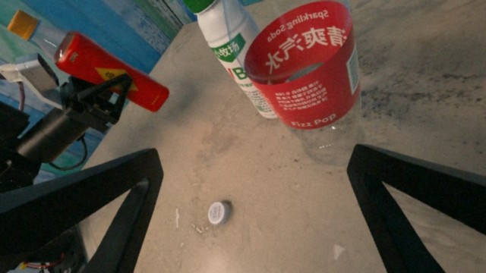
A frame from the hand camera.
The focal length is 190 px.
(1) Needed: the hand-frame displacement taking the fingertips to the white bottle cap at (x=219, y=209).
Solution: 3.8 centimeters left, 17.6 centimeters down and 11.9 centimeters forward from the fingertips.
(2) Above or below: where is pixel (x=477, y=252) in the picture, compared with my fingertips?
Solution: Pixel (x=477, y=252) appears below the fingertips in the picture.
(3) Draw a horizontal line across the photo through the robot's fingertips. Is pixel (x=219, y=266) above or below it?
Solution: Pixel (x=219, y=266) appears below the robot's fingertips in the photo.
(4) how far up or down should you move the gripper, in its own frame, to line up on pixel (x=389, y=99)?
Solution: The up/down offset of pixel (x=389, y=99) from the tool axis, in the gripper's frame, is 3.1 centimeters down.
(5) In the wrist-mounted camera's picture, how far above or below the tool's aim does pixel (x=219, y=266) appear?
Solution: Move 21.9 centimeters down.
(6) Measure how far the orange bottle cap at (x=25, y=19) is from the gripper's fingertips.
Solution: About 35.5 centimeters from the orange bottle cap at (x=25, y=19).
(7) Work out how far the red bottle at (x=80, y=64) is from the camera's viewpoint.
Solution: 28.3 centimeters or so.
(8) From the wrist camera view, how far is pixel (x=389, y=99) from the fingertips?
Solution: It's 23.5 centimeters.
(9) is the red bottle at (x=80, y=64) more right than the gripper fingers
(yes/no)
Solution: No
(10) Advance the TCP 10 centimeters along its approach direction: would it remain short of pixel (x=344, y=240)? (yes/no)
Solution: No
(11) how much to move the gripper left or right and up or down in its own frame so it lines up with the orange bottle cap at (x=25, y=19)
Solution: The sideways and vertical offset from the gripper's axis to the orange bottle cap at (x=25, y=19) is 27.5 centimeters left and 5.2 centimeters up.
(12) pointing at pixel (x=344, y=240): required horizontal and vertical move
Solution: The offset is 9.6 centimeters right and 13.8 centimeters down.
